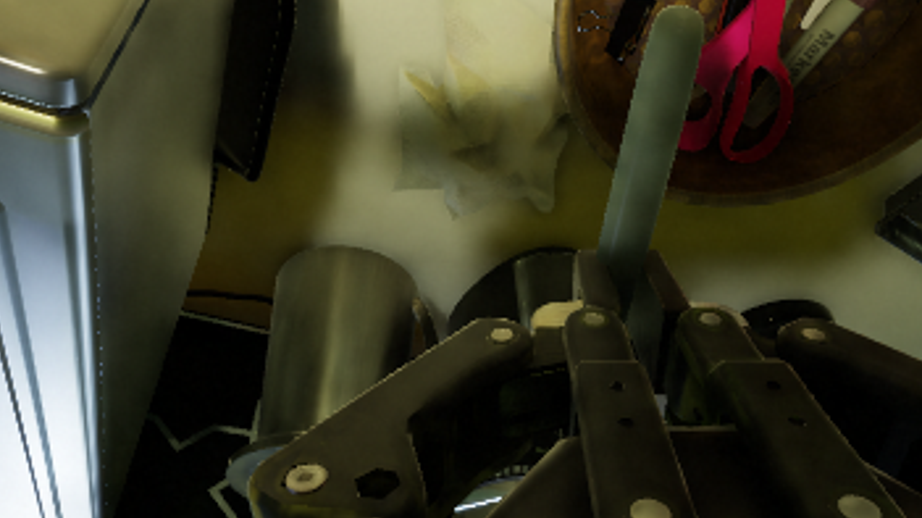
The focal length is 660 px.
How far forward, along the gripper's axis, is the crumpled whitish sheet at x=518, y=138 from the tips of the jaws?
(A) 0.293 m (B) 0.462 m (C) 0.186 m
A
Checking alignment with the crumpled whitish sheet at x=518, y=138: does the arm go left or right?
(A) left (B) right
A
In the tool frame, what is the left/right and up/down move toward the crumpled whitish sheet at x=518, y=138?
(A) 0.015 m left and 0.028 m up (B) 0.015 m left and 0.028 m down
B
